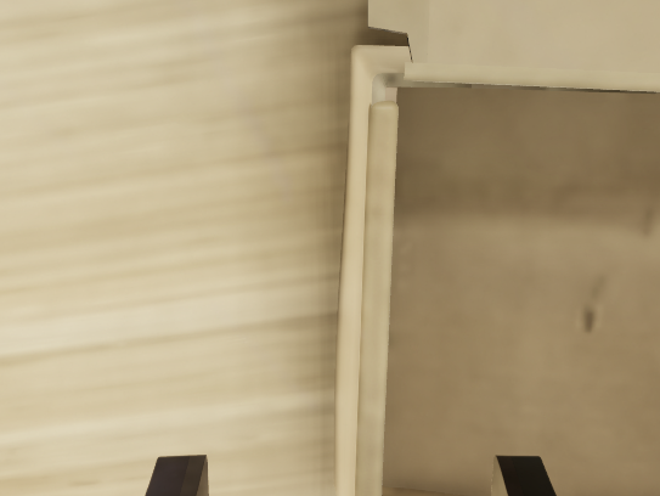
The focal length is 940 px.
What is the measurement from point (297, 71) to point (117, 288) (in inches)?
3.89

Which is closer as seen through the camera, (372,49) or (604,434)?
(372,49)

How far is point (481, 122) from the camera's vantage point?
309 mm

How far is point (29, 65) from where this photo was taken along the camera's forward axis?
12.17 inches

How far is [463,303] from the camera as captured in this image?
0.324m

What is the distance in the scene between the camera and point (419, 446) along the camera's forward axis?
0.340 meters

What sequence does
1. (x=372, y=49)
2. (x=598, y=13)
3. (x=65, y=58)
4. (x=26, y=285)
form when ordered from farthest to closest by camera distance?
(x=26, y=285) > (x=65, y=58) > (x=372, y=49) > (x=598, y=13)

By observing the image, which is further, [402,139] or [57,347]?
[57,347]

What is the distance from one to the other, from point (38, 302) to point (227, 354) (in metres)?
0.069

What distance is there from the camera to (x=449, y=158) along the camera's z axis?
31.2cm

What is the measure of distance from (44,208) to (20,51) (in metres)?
0.053

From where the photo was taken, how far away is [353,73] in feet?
0.980

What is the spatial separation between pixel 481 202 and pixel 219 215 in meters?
0.089

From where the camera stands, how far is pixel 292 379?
338 millimetres

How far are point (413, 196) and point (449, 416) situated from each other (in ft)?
0.265

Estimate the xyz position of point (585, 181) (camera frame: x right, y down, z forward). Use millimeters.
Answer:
(84, -22, 309)

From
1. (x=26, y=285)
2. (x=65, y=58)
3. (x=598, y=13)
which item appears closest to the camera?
(x=598, y=13)

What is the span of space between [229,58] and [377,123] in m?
0.117

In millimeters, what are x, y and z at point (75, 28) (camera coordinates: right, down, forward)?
(-83, -72, 306)

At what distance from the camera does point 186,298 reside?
0.330m

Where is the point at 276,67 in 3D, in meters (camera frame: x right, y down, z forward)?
(-0.018, -0.059, 0.308)

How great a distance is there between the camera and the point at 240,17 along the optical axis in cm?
30.4

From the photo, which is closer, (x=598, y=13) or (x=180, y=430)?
(x=598, y=13)
